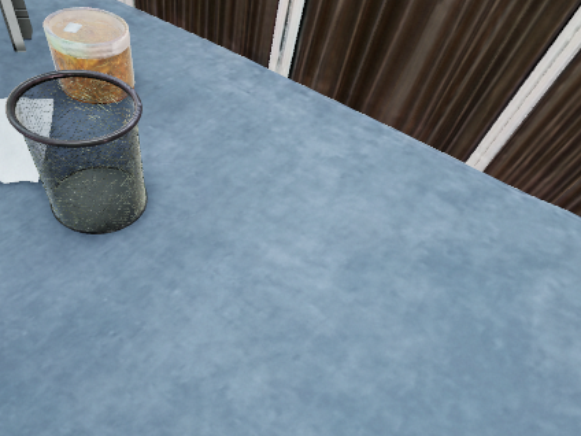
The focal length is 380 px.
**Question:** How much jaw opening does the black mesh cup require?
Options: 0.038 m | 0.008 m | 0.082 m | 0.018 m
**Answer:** 0.082 m

